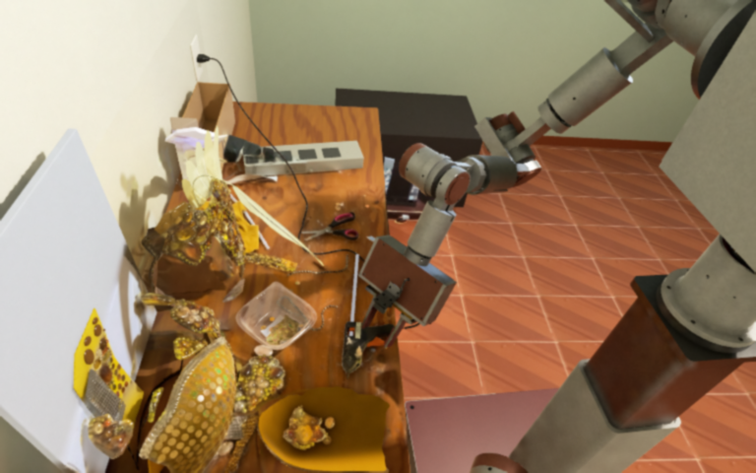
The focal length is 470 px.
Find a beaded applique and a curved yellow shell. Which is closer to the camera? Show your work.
Beaded applique: at (116, 442), depth ≈ 67.8 cm
Curved yellow shell: at (364, 420), depth ≈ 83.7 cm
Compare the depths: 67.8 < 83.7
Answer: beaded applique
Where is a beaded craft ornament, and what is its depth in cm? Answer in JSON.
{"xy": [180, 231], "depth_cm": 81.2}
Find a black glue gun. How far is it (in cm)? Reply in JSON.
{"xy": [352, 343], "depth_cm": 93.2}
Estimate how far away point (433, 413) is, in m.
1.402
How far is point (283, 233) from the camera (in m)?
0.728
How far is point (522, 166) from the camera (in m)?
0.969
